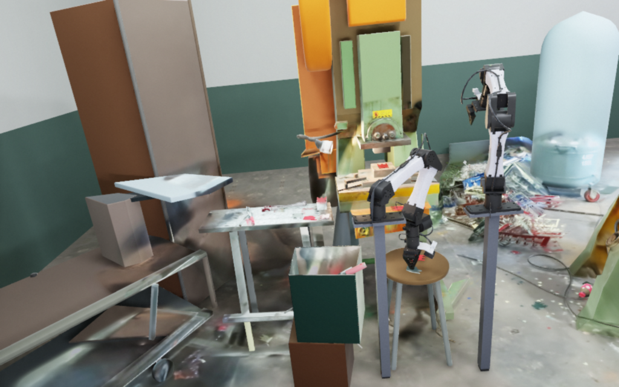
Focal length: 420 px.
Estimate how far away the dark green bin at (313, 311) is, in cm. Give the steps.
Real size ≈ 42.2 cm
Edges: (325, 246), (328, 342)
Size in pixels = sqrt((328 - 325)^2 + (342 - 246)^2) = 96 px
Distance = focal length * real size / size in pixels = 420 * 42.2 / 96 = 184.6 cm
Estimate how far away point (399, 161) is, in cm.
236.0
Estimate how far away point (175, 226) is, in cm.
246.5
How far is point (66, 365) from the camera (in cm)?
205.9
